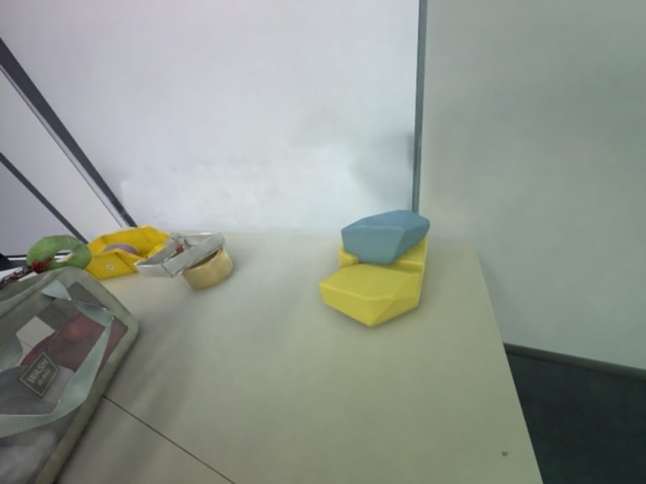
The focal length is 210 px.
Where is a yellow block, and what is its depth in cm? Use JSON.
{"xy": [379, 301], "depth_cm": 25.7}
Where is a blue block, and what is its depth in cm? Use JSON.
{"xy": [365, 243], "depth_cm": 29.4}
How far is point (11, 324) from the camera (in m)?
0.22
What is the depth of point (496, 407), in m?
0.20
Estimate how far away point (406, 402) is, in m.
0.22
